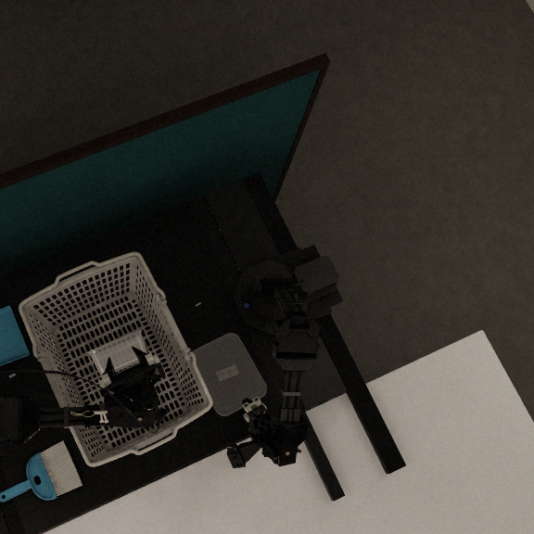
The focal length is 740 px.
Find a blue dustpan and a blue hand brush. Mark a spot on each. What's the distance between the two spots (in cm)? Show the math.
Blue dustpan: at (0, 332), depth ~ 201.3 cm
Blue hand brush: at (65, 469), depth ~ 192.1 cm
Gap across the image ~ 39.7 cm
Depth gap = 201.3 - 192.1 = 9.2 cm
Distance = sqrt(gap across the image**2 + depth gap**2) = sqrt(39.7**2 + 9.2**2) = 40.8 cm
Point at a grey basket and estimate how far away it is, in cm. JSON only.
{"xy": [190, 359], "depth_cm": 179.5}
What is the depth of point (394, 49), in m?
3.222
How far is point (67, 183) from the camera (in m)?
2.001
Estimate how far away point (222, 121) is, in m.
2.066
